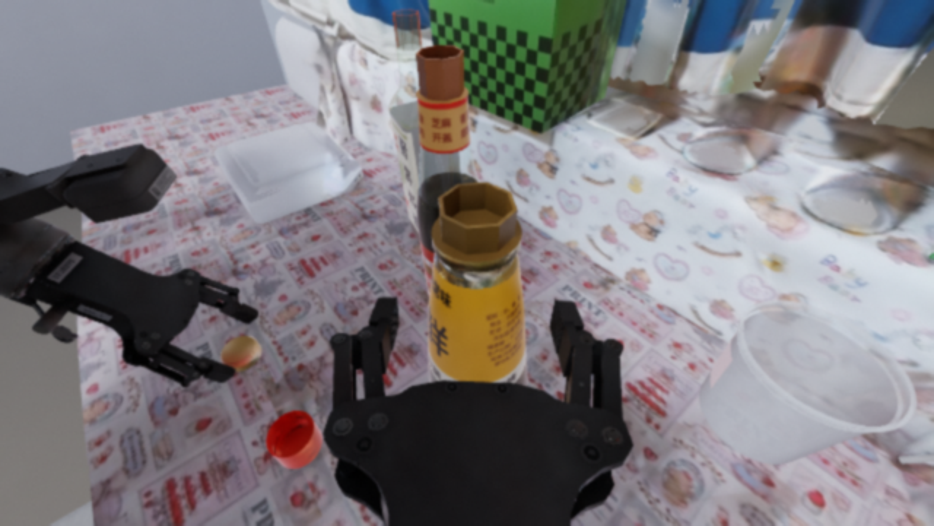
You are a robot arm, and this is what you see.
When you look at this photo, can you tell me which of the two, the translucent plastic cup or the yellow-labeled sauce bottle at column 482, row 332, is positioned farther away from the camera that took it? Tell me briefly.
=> That's the translucent plastic cup.
